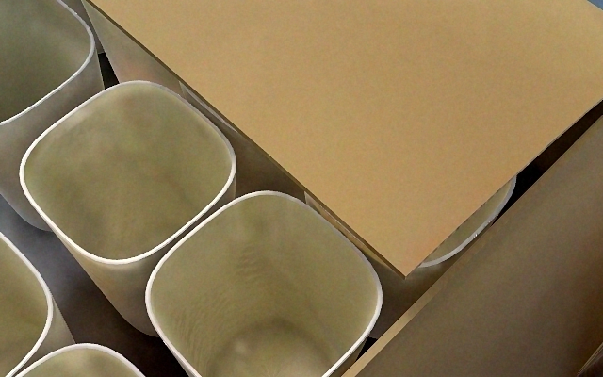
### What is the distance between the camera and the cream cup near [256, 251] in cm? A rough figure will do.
46

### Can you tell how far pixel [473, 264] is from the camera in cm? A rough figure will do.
40

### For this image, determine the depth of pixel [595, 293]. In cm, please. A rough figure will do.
55

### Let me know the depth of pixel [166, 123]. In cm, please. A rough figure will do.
48

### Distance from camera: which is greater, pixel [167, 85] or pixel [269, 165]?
pixel [167, 85]

